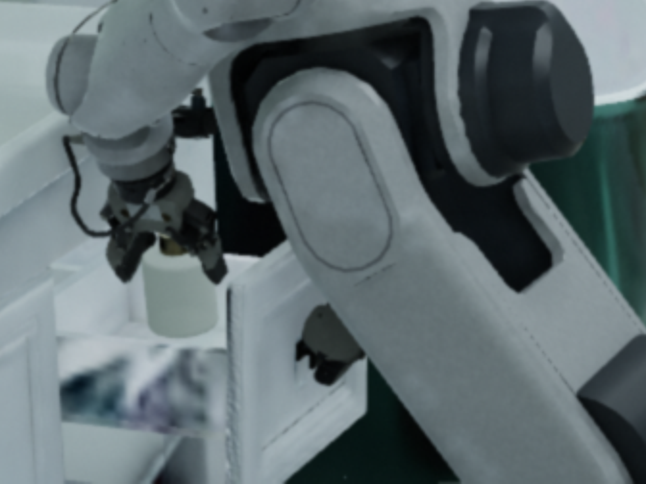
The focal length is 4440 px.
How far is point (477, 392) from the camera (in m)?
3.935
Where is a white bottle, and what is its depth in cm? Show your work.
Position in the image: (177, 310)
Edges: (176, 255), (185, 337)
Size in pixels = √((185 - 176)² + (337 - 255)²) = 82 px
True size ≈ 7.8 cm
Depth = focal length × true size / size in pixels = 4440 × 7.8 / 82 = 422.3 cm
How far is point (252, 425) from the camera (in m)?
4.060
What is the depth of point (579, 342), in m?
3.989
